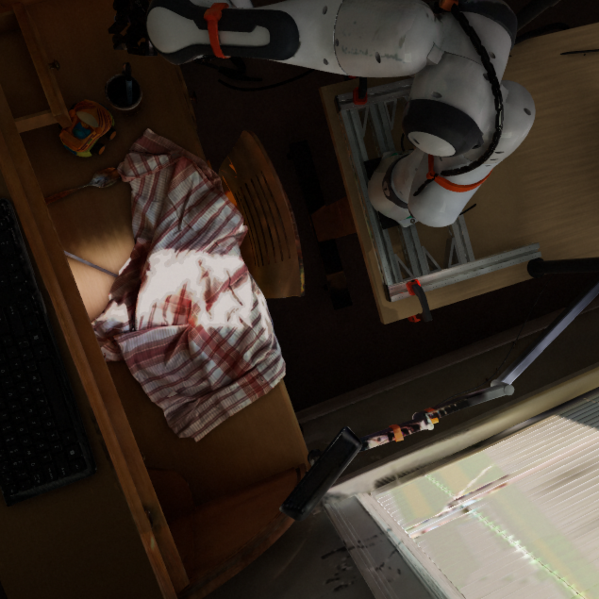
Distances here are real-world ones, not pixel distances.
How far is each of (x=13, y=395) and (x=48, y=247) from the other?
0.789 feet

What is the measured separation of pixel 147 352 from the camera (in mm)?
1361

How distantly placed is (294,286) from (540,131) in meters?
0.778

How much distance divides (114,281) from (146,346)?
0.531 ft

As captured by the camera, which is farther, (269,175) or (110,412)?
(269,175)

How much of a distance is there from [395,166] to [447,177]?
301 millimetres

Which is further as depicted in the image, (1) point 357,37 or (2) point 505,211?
(2) point 505,211

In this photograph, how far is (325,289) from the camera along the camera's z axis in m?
2.138

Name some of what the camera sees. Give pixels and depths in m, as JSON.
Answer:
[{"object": "metal spoon", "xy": [102, 175], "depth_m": 1.348}, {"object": "orange striped toy car", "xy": [81, 139], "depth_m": 1.305}, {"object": "black keyboard", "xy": [1, 365], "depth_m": 0.915}]

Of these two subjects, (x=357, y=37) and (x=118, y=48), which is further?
(x=118, y=48)

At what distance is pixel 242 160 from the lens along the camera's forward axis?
4.844 feet

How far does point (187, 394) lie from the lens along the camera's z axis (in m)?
1.383

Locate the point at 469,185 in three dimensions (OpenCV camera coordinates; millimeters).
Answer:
(294, -198, 1019)

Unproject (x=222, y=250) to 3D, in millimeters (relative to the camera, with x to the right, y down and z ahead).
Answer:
(-180, -114, 1392)

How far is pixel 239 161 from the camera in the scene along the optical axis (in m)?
1.495

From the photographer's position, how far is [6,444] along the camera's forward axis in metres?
0.916

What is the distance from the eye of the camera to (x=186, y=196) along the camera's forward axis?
1.370 meters

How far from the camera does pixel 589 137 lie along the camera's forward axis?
61.58 inches
